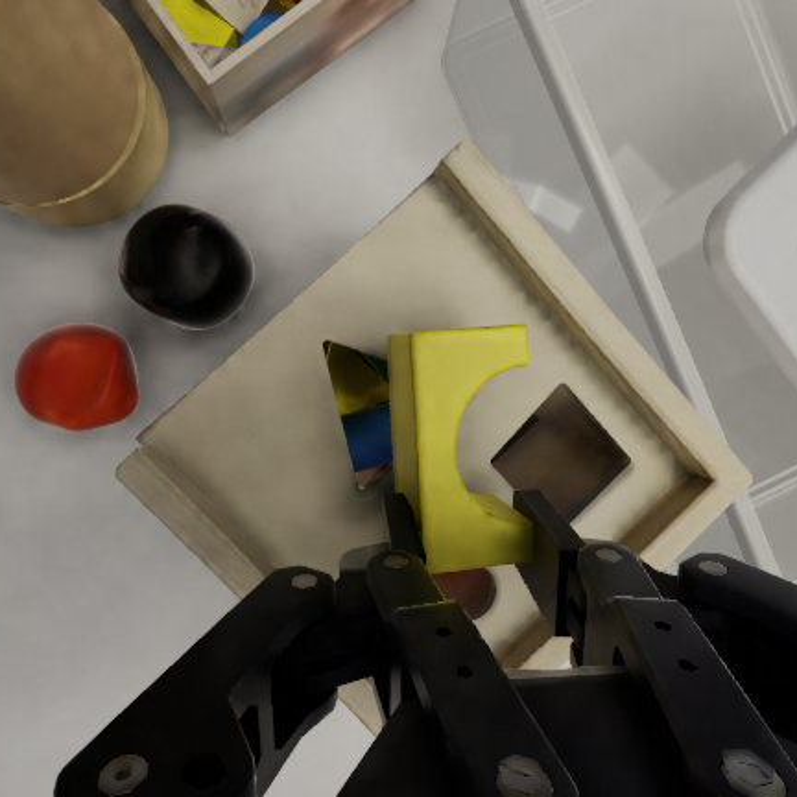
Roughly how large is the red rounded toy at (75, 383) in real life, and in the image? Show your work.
Actual size ≈ 5.1 cm
Endpoints: (75, 323), (75, 431)
Size in pixels = 431 − 323 = 108 px
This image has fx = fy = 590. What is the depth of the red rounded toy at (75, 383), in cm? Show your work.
Distance = focal length × actual size / size in pixels = 590 × 5.1 / 108 = 27.9 cm
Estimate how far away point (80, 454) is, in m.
0.307
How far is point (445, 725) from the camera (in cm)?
7.4
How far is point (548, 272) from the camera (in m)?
0.172
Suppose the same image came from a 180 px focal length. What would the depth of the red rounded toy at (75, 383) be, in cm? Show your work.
Distance = focal length × actual size / size in pixels = 180 × 5.1 / 108 = 8.5 cm
